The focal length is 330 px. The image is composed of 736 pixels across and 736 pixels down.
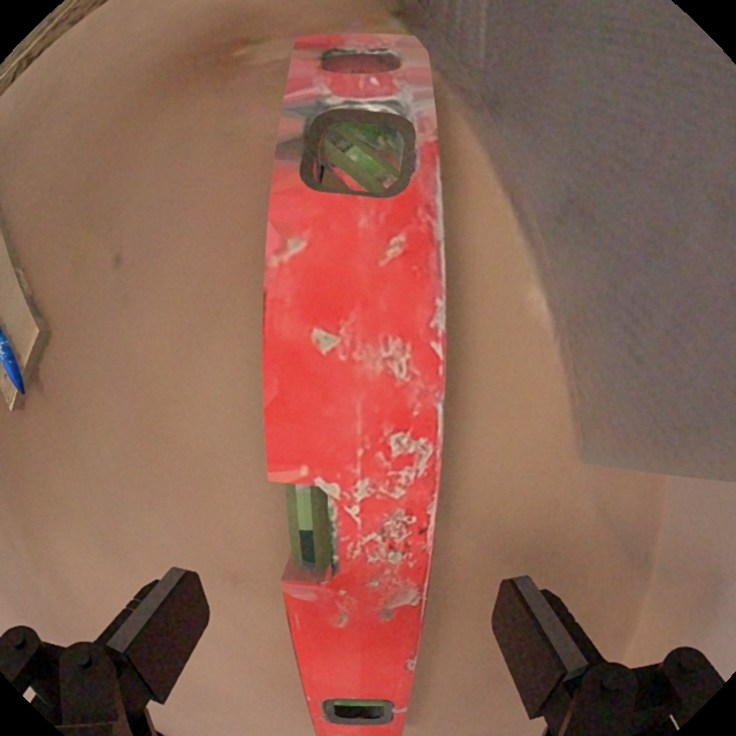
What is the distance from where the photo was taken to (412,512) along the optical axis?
10.7 centimetres

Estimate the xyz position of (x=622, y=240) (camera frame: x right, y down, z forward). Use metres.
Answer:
(0.086, -0.043, 0.082)

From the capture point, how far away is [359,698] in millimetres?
117

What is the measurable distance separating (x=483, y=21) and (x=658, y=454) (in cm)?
20.0

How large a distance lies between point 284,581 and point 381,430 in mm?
76

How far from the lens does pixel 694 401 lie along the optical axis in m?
0.07

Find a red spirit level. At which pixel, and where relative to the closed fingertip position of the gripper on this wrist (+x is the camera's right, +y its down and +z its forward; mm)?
(386, 299), offset (12, -88, 23)

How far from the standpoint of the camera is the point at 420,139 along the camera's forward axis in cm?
9.8

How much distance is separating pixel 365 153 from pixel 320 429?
10.0 cm

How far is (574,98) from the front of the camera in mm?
72

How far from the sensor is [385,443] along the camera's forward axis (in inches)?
4.14

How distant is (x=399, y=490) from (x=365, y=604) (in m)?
0.06

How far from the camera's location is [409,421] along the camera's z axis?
105 mm

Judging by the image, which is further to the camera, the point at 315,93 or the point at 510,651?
the point at 315,93

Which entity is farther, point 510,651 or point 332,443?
point 332,443

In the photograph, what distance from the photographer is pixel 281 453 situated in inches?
4.16

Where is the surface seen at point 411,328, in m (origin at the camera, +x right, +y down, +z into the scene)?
(0.014, -0.013, 0.103)

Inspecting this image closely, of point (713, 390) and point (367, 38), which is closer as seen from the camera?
point (713, 390)
